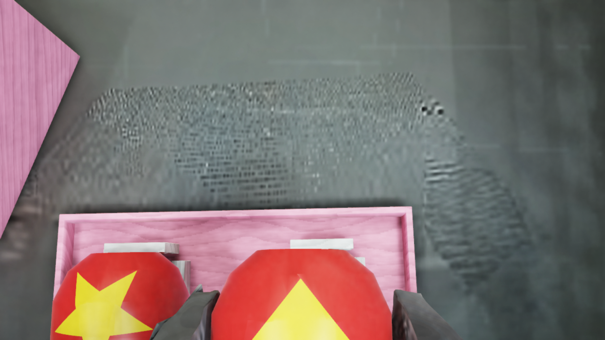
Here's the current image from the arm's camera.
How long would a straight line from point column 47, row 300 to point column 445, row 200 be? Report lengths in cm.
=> 18 cm
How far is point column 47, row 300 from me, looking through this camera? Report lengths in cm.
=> 21 cm
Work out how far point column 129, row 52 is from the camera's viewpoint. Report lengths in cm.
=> 23 cm
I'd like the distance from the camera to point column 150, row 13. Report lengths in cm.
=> 23 cm
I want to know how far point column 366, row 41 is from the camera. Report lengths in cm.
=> 23 cm
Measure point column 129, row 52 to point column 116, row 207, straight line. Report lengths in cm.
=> 7 cm
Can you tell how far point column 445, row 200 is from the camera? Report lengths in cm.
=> 21 cm
